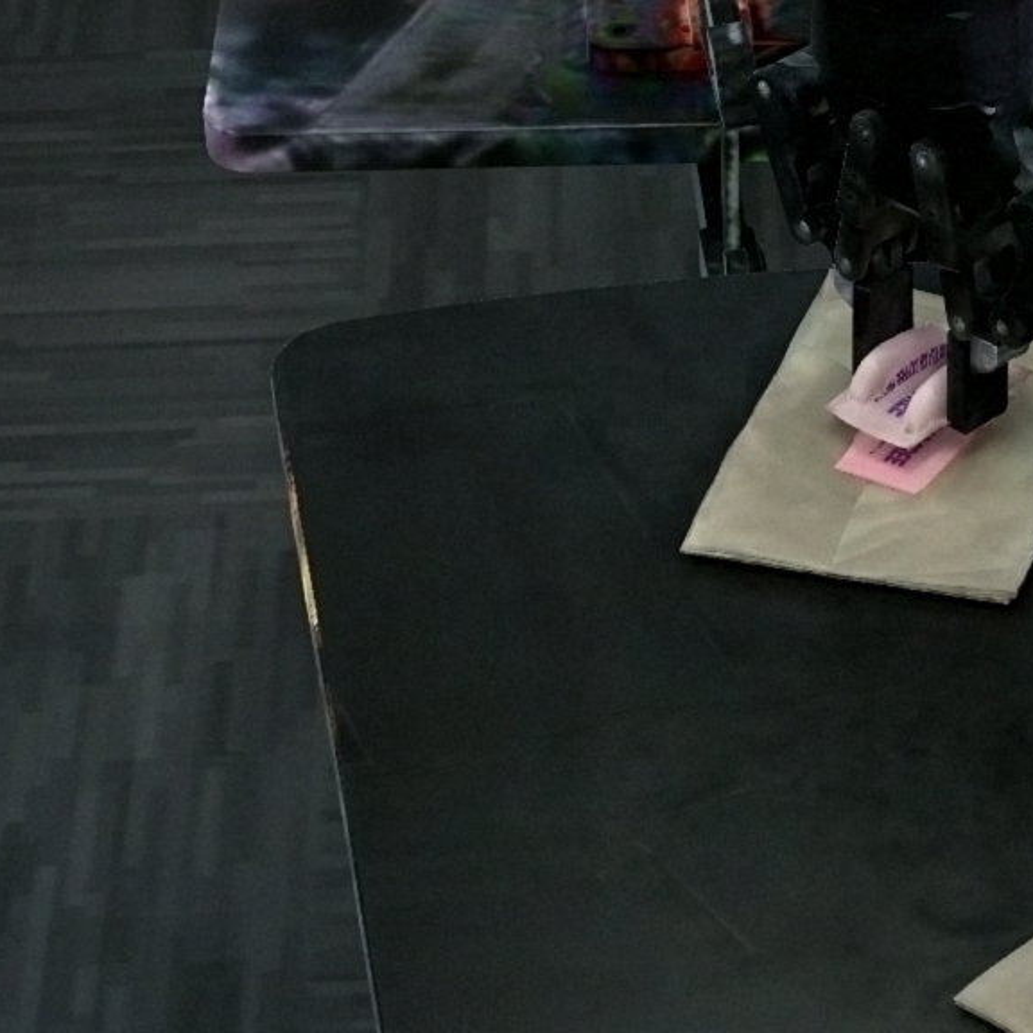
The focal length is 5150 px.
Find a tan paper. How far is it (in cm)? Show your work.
Pixel: (793, 510)
Endpoints: (735, 442), (860, 494)
Size in pixels = √((860 - 735)² + (494 - 442)²) = 135 px
Real size ≈ 4.4 cm
Depth = focal length · real size / size in pixels = 5150 · 4.4 / 135 = 167.9 cm
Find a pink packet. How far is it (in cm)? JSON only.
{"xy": [899, 404], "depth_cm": 165.2}
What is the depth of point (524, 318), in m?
1.739
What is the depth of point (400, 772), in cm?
153.3
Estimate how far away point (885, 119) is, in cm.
160.3
